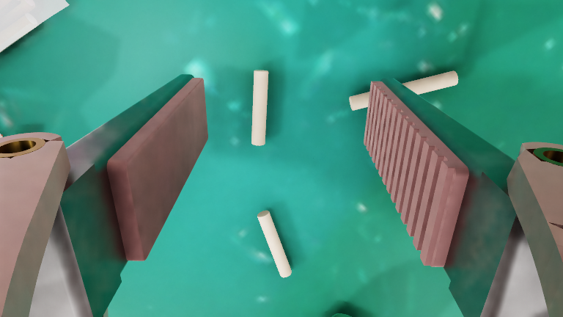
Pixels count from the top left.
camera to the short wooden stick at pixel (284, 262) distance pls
Approx. 150mm
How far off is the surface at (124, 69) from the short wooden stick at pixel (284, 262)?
Approx. 97mm
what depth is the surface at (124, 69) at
Approx. 130mm
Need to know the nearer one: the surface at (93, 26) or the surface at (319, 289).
The surface at (93, 26)
